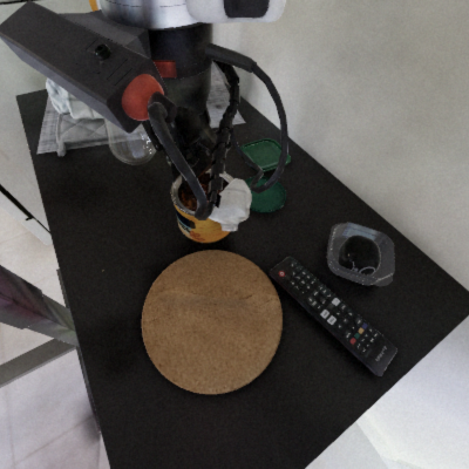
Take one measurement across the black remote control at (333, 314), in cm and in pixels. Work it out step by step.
Real size ≈ 4.2 cm
Endpoints: (323, 326), (344, 303)
Size in the image = √((344 - 323)² + (326 - 303)²) = 31 px
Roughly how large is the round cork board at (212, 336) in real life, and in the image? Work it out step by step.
Real size ≈ 18.1 cm
Endpoints: (212, 250), (212, 393)
Size in the image = 393 - 250 = 143 px
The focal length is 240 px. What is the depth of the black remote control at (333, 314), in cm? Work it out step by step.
Depth = focal length × real size / size in the image = 240 × 4.2 / 31 = 32.5 cm
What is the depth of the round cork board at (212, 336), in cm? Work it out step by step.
Depth = focal length × real size / size in the image = 240 × 18.1 / 143 = 30.4 cm
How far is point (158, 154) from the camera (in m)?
0.50
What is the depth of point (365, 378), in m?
0.29
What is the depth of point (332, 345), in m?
0.31
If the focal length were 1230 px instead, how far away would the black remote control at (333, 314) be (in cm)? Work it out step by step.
Depth = focal length × real size / size in the image = 1230 × 4.2 / 31 = 166.6 cm
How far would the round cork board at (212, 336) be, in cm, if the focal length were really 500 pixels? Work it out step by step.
Depth = focal length × real size / size in the image = 500 × 18.1 / 143 = 63.3 cm
